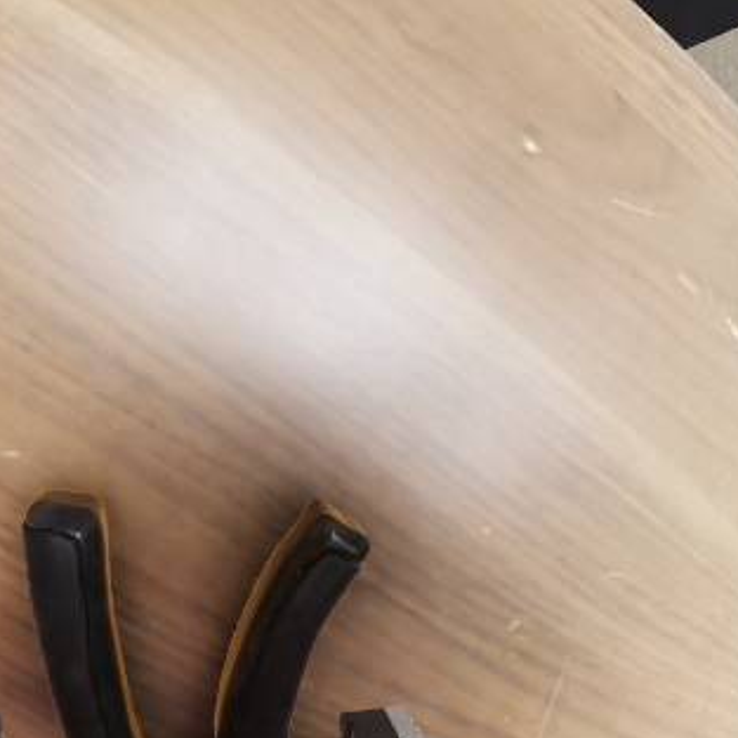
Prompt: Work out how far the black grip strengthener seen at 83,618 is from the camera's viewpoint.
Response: 15.8 cm

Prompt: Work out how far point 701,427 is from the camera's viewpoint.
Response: 22.7 cm

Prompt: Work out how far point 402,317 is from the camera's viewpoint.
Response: 19.5 cm

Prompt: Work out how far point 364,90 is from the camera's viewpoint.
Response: 18.6 cm

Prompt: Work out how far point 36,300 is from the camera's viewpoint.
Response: 16.9 cm

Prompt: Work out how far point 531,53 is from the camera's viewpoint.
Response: 19.8 cm

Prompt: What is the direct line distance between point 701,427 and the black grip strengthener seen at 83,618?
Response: 18.9 cm

